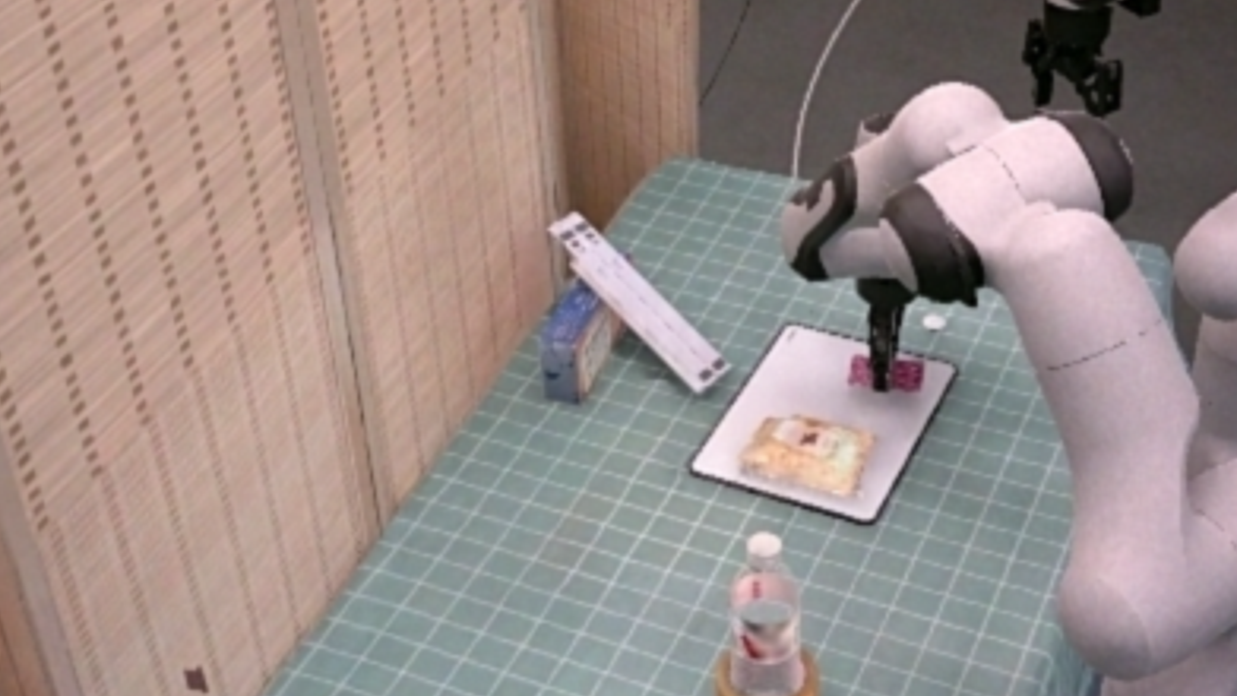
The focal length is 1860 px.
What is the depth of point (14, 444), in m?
1.419
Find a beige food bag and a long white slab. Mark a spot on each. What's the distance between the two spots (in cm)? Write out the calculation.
Beige food bag: at (827, 460), depth ≈ 204.6 cm
Long white slab: at (599, 273), depth ≈ 220.3 cm
Difference across the image ≈ 33.1 cm
Depth difference = 220.3 - 204.6 = 15.7 cm
Distance = sqrt(difference across the image^2 + depth difference^2) = sqrt(33.1^2 + 15.7^2) = 36.6 cm
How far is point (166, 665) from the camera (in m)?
1.669
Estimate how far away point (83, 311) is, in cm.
146.7
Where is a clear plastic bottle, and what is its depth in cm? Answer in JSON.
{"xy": [773, 627], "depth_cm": 168.8}
